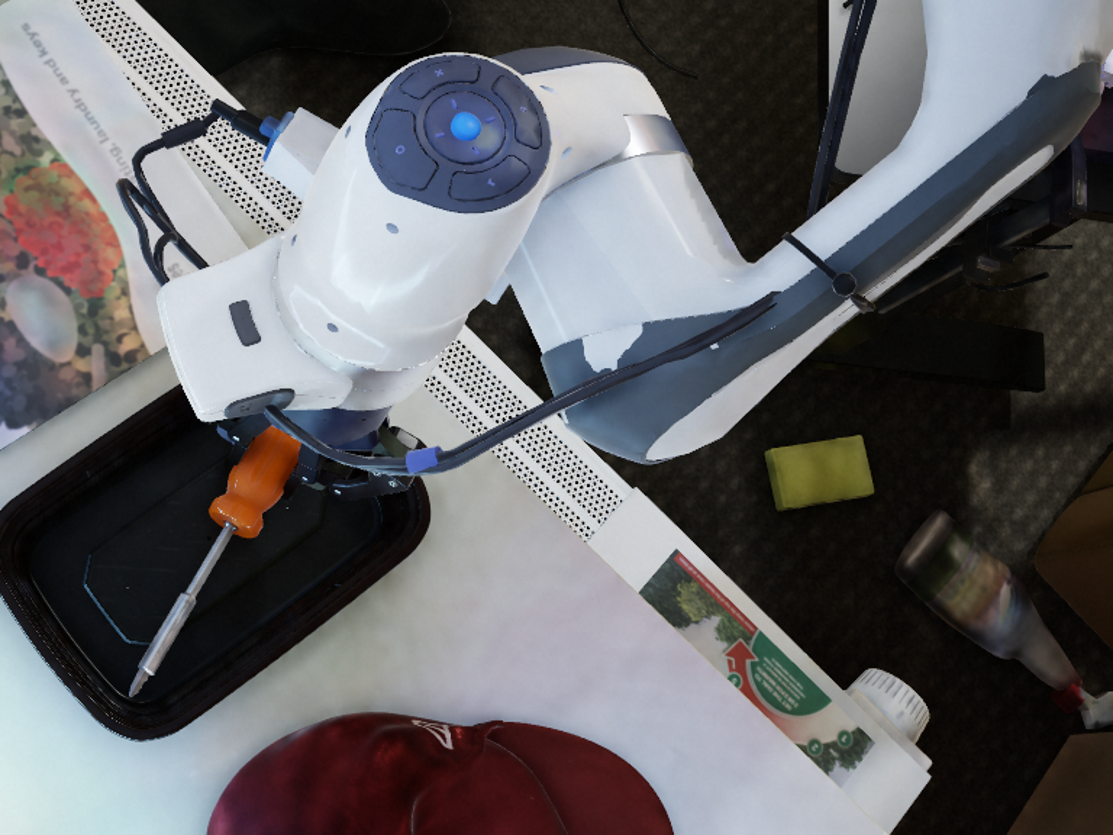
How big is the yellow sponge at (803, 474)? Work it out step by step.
True span ≈ 11.7 cm
Opposite edges: (769, 480), (867, 464)
Apparent span = √((867 − 769)² + (480 − 464)²) = 99 px
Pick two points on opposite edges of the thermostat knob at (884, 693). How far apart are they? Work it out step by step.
True span ≈ 6.0 cm
Opposite edges: (861, 674), (925, 726)
Apparent span = √((925 − 861)² + (726 − 674)²) = 82 px
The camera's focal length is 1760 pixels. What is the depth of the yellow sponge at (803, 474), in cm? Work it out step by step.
Depth = focal length × true span ÷ apparent span = 1760 × 11.7 ÷ 99 = 208.0 cm
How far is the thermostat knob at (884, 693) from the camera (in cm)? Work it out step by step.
Depth = focal length × true span ÷ apparent span = 1760 × 6.0 ÷ 82 = 128.8 cm
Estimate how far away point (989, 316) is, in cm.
209.5
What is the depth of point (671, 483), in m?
1.932
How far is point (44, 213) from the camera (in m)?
1.003
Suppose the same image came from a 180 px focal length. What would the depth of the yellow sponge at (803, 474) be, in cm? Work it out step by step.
Depth = focal length × true span ÷ apparent span = 180 × 11.7 ÷ 99 = 21.3 cm
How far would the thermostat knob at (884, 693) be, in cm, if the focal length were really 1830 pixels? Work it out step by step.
Depth = focal length × true span ÷ apparent span = 1830 × 6.0 ÷ 82 = 133.9 cm
